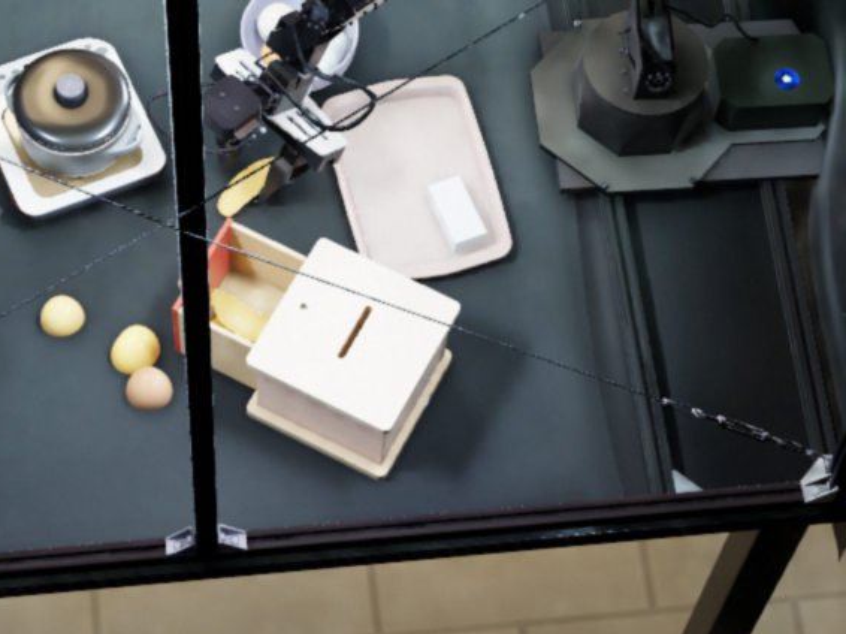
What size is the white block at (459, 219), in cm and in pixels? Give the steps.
Actual size ≈ 7.2 cm
Edges: (441, 181), (472, 246)
Size in the image = √((472 - 441)² + (246 - 181)²) = 72 px
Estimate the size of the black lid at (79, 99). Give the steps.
Actual size ≈ 11.4 cm
Edges: (11, 99), (131, 99)
Size in the image = 131 - 11 = 120 px
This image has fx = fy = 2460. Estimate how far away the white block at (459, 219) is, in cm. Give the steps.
Depth = focal length × actual size / size in the image = 2460 × 7.2 / 72 = 246.0 cm
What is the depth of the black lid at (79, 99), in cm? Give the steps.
Depth = focal length × actual size / size in the image = 2460 × 11.4 / 120 = 233.7 cm
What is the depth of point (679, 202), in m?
2.46
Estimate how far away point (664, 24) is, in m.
2.30
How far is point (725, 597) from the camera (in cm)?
255.3
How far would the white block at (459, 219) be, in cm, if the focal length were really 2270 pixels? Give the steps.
Depth = focal length × actual size / size in the image = 2270 × 7.2 / 72 = 227.0 cm
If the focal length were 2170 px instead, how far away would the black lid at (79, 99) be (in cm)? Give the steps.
Depth = focal length × actual size / size in the image = 2170 × 11.4 / 120 = 206.2 cm
